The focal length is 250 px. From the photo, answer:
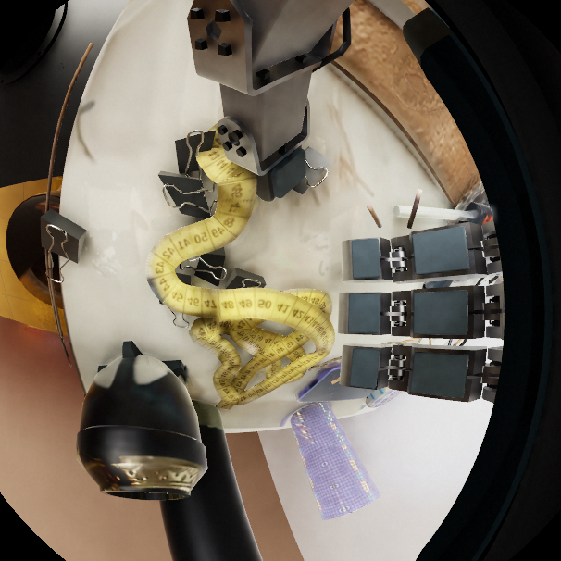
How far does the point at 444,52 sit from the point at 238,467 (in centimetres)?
115.3

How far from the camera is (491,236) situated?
9.1 centimetres

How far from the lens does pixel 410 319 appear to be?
123 mm

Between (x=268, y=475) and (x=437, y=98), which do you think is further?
(x=268, y=475)

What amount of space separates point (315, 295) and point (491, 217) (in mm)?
189

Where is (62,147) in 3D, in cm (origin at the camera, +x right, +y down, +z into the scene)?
(-35.1, -21.2, 24.1)

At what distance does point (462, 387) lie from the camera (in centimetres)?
8.7

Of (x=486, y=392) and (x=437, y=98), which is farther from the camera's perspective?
(x=437, y=98)

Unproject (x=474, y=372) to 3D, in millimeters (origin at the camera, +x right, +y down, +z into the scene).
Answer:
(93, 44, 86)

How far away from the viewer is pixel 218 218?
0.115 metres

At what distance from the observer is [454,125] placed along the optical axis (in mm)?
126

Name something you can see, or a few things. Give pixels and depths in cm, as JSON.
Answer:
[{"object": "yellow tape measure", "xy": [230, 211], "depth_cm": 11.0}, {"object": "binder clip", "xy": [71, 240], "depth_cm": 10.0}, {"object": "purple patterned cylinder", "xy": [340, 464], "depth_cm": 25.4}, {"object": "round dark pot", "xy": [135, 404], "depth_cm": 12.1}]

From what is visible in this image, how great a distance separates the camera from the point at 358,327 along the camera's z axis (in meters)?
0.130

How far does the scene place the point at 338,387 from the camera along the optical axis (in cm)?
30.1

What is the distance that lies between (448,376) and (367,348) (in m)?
0.048

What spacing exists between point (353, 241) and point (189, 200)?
9.3 centimetres

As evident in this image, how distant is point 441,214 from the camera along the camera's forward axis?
163 mm

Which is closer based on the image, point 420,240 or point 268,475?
point 420,240
